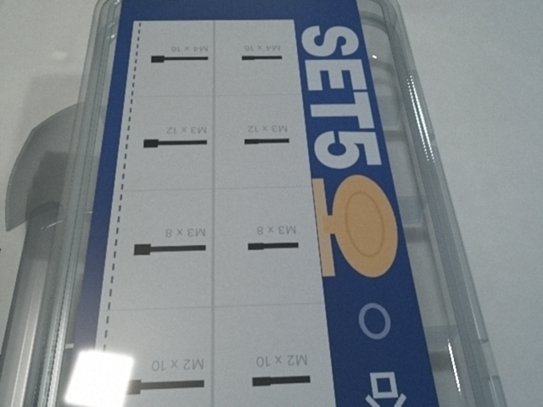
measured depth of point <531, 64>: 5.8 in.
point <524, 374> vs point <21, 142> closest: Point <524, 374>.
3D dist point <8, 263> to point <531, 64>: 5.1 in.
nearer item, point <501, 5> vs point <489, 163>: Point <489, 163>.
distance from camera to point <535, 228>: 4.7 in.
